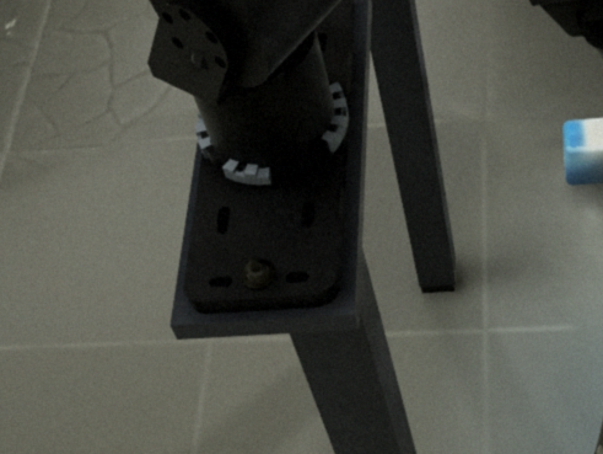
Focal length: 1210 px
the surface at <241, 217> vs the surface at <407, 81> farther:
surface at <407, 81>
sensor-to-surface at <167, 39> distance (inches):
20
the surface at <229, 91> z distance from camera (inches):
20
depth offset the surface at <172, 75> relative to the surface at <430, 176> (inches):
-31
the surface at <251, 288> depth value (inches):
21
